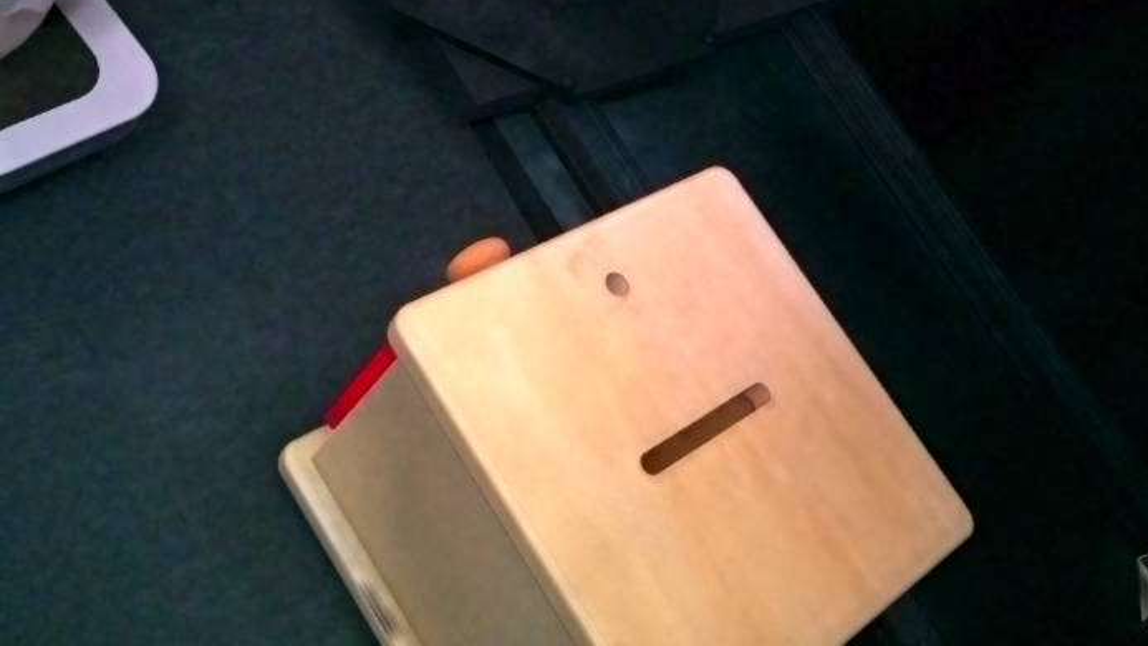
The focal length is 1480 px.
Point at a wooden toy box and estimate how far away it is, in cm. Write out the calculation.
Pixel: (681, 413)
Endpoints: (377, 640), (836, 319)
Apparent size = √((836 - 377)² + (640 - 319)²) = 560 px
True size ≈ 18.4 cm
Depth = focal length × true size / apparent size = 1480 × 18.4 / 560 = 48.6 cm
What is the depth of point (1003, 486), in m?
0.67
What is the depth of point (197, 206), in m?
0.54
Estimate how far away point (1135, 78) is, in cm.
63.4
